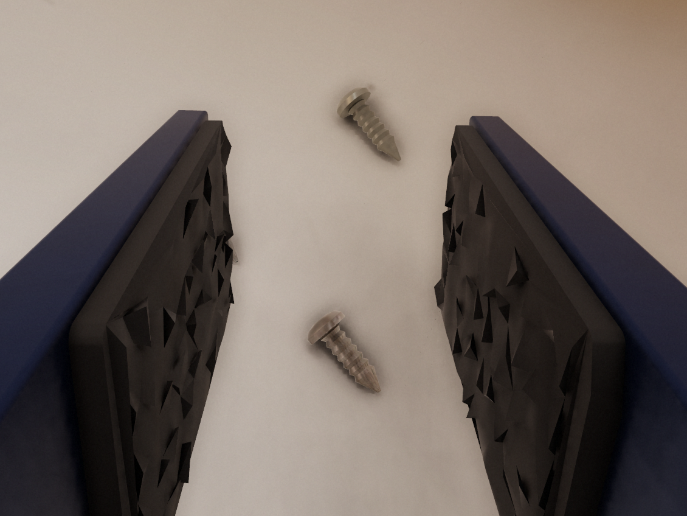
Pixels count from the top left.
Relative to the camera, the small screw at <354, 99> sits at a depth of 124 mm.
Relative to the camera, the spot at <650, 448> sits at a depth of 38 mm.
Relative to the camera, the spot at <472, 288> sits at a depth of 73 mm.
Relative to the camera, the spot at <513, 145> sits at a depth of 75 mm.
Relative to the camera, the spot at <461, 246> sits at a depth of 80 mm.
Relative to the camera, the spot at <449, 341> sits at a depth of 86 mm.
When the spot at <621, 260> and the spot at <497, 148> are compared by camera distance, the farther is the spot at <497, 148>.
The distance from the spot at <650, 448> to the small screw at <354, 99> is 94 mm.
